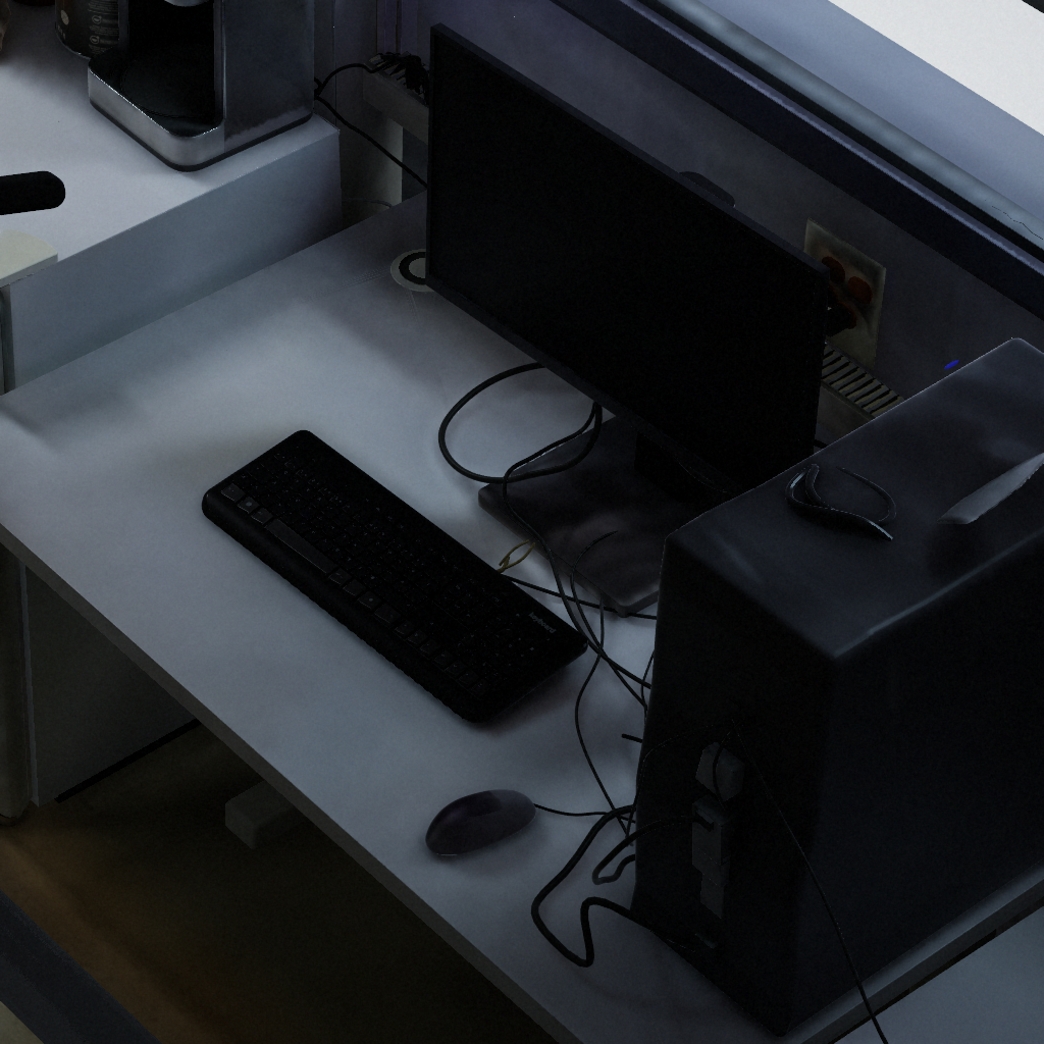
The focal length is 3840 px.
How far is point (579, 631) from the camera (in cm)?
401.1
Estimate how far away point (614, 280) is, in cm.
390.2
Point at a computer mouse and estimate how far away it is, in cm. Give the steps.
Pixel: (488, 813)
Edges: (425, 838), (533, 802)
Span in the image = √((533 - 425)² + (838 - 802)²) = 114 px
Actual span ≈ 11.5 cm
Distance from the camera = focal length · actual span / span in the image = 3840 · 11.5 / 114 = 387.4 cm
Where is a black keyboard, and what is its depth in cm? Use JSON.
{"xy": [307, 504], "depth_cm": 412.2}
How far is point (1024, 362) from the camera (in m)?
3.612
